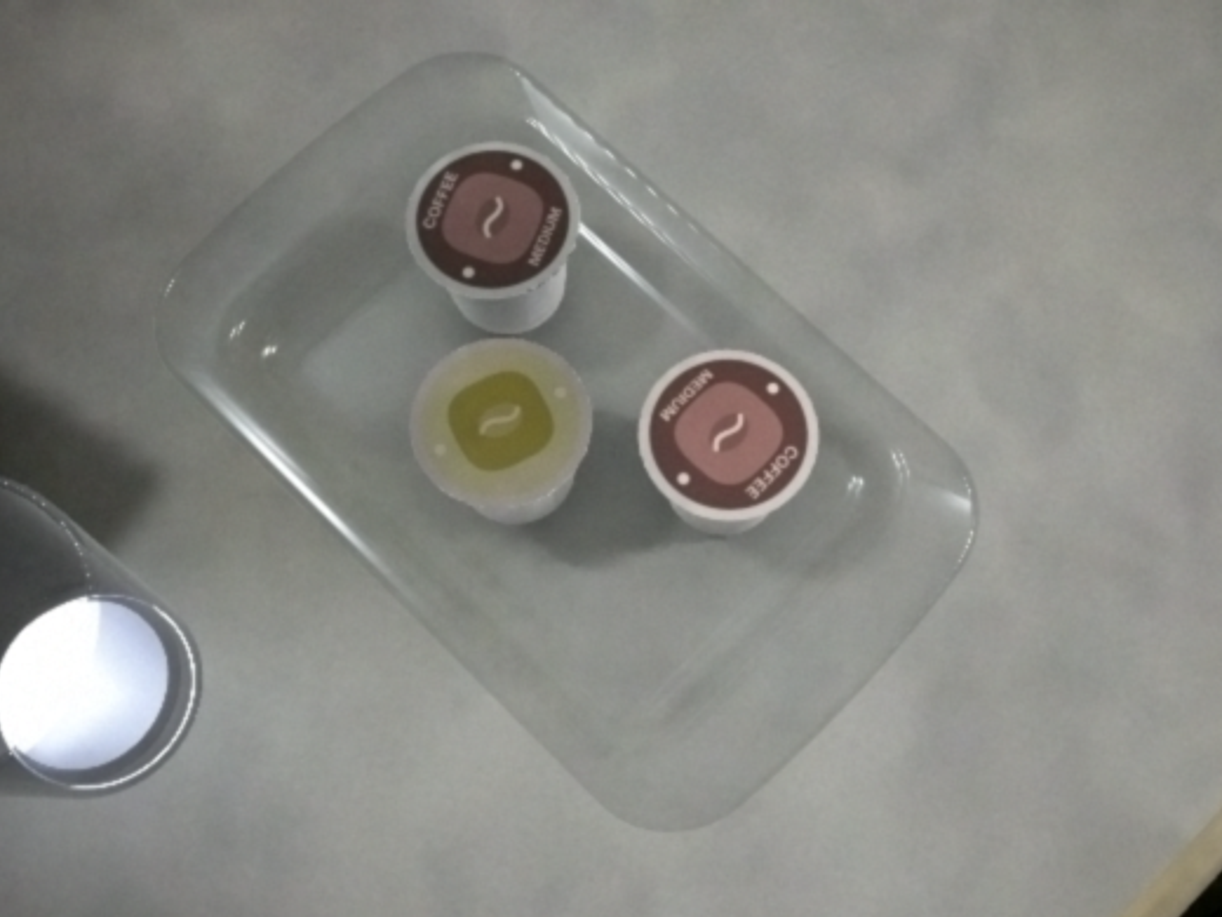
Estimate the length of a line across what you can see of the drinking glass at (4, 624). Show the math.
True size ~ 7.6 cm
Endpoints: (4, 477), (4, 797)
Size in pixels = 797 - 477 = 320 px
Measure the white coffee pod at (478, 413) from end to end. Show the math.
True size ~ 5.1 cm
Endpoints: (420, 385), (580, 464)
Size in pixels = sqrt((580 - 420)**2 + (464 - 385)**2) = 178 px
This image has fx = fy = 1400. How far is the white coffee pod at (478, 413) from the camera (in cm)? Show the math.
Depth = focal length * true size / size in pixels = 1400 * 5.1 / 178 = 40.1 cm
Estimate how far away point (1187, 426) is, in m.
0.45
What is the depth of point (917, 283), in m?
0.46
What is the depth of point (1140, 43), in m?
0.49
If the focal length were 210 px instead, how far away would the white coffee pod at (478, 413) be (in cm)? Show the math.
Depth = focal length * true size / size in pixels = 210 * 5.1 / 178 = 6.0 cm
